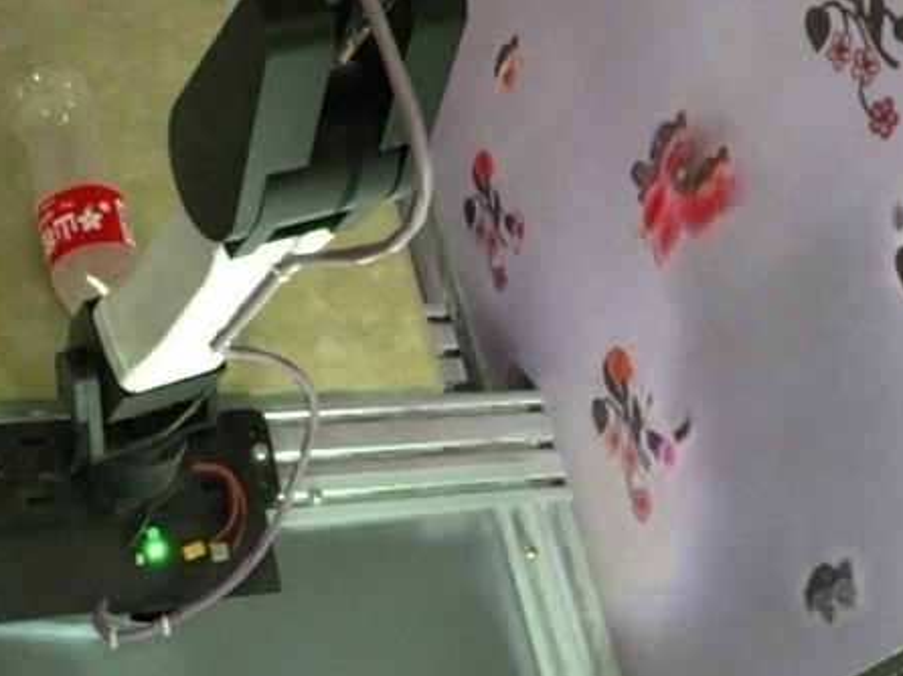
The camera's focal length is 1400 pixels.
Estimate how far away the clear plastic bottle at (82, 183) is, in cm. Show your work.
Actual size ≈ 5.2 cm
Endpoints: (36, 196), (112, 176)
Size in the image = √((112 − 36)² + (196 − 176)²) = 79 px
Depth = focal length × actual size / size in the image = 1400 × 5.2 / 79 = 92.2 cm
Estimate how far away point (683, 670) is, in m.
0.877
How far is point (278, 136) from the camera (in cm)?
53.0
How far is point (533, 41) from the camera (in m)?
1.043
